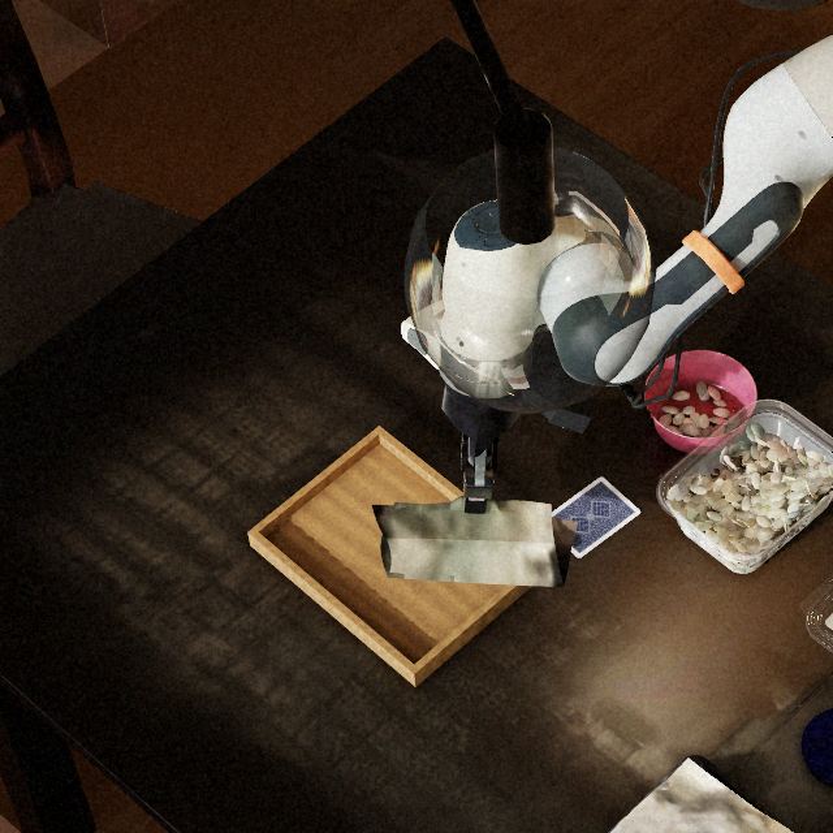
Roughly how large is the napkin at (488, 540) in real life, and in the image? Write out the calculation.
True span ≈ 19.0 cm
Edge pixels: (382, 535), (572, 544)
Span in pixels = √((572 - 382)² + (544 - 535)²) = 190 px
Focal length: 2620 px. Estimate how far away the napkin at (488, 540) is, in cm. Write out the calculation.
Distance = focal length × true span / span in pixels = 2620 × 19.0 / 190 = 262.0 cm
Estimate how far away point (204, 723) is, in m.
2.63
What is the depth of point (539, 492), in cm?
277.1
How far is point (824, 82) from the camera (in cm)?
233.3
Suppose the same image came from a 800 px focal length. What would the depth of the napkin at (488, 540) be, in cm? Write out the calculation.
Distance = focal length × true span / span in pixels = 800 × 19.0 / 190 = 80.0 cm
